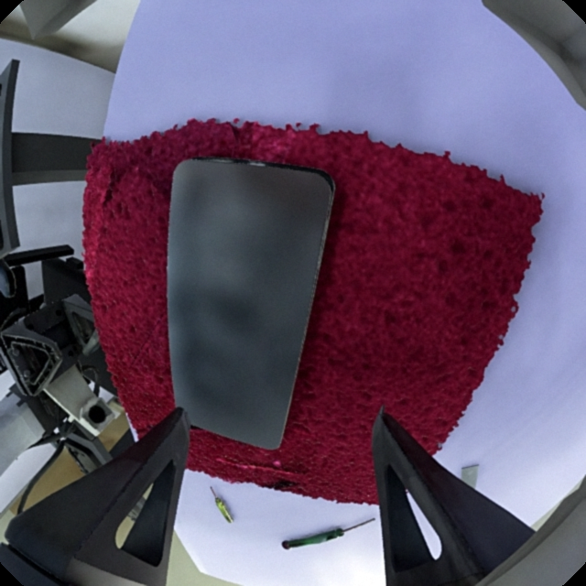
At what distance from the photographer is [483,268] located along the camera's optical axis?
0.112 metres

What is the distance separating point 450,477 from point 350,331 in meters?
0.088

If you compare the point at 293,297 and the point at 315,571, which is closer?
the point at 293,297

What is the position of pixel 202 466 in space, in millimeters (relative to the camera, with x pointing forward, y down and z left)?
(202, 155, 80)

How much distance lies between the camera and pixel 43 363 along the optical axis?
0.174m

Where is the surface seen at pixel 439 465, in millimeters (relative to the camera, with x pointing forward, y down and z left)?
(58, 48, -41)

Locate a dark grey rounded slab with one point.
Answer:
(253, 297)

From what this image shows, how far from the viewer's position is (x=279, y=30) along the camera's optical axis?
0.094 m

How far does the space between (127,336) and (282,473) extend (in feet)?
0.511

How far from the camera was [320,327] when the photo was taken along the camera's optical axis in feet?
0.446

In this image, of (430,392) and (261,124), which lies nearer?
(261,124)

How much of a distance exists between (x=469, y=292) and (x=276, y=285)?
94mm

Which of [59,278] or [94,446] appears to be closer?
[94,446]

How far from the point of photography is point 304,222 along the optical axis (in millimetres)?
107

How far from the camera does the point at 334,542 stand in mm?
232

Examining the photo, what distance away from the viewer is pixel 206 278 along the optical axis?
12.3 centimetres

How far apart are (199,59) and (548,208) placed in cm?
20.4

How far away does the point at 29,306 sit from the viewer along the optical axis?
70.4 centimetres
